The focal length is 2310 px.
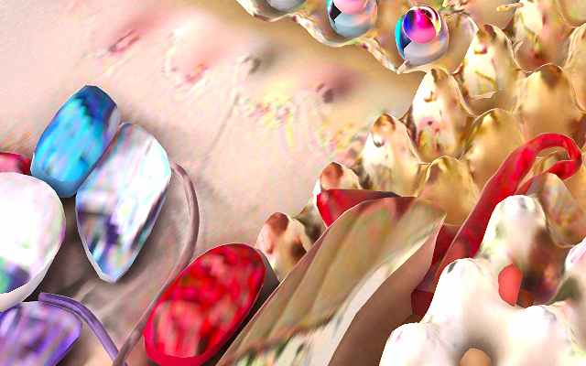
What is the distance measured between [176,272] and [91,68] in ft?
0.588

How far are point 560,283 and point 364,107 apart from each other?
25.2cm

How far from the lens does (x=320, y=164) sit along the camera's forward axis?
148.0 centimetres

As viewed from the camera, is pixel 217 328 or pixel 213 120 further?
pixel 213 120

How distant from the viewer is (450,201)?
4.694ft

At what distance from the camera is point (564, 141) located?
1416mm

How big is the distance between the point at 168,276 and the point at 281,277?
0.236ft

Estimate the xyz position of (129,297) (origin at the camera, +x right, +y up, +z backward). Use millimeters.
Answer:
(-100, -71, -1419)

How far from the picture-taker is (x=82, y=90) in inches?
58.87

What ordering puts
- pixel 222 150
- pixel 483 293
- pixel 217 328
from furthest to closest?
pixel 222 150 > pixel 217 328 > pixel 483 293

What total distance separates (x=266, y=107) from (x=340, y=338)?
0.260 metres

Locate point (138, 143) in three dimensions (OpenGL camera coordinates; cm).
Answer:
(-9.9, 2.5, -147.8)

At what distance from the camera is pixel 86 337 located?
1402 millimetres

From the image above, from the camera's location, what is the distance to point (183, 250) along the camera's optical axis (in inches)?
56.50

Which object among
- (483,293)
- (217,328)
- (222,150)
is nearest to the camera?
(483,293)

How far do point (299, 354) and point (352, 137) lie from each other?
0.227 m

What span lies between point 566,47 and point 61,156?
0.338 metres

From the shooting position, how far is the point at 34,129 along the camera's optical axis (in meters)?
1.496

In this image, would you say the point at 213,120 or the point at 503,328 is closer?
the point at 503,328

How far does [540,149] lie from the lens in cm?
141.0

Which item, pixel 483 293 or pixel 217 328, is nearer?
pixel 483 293

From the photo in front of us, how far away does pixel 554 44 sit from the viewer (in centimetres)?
152.3

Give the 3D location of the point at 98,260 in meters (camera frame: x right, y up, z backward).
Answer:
(-0.120, -0.048, -1.426)
